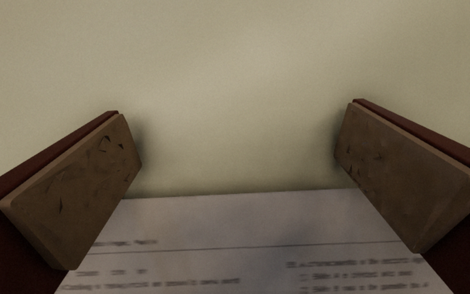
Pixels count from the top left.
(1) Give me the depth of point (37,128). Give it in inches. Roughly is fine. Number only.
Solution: 3
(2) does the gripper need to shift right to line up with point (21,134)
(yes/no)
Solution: no
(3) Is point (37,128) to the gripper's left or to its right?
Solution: left
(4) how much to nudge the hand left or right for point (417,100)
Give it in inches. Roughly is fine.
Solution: right 3
